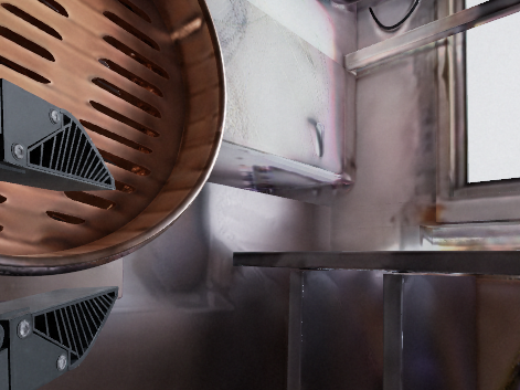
Operator: the steel shelf rack at column 389, row 387 relative to the jaws, all three axes please
[cm] Roughly is fine.
Robot: right 20, down 18 and forward 32
Operator: Would the gripper have to move left or right to meet point column 41, row 198?
Robot: left
Operator: Depth estimate for point column 89, row 71, please. [cm] Roughly is fine.
Robot: 23
Operator: In which lateral direction, left or right, does point column 89, row 71 sit relative to the gripper?
Robot: left
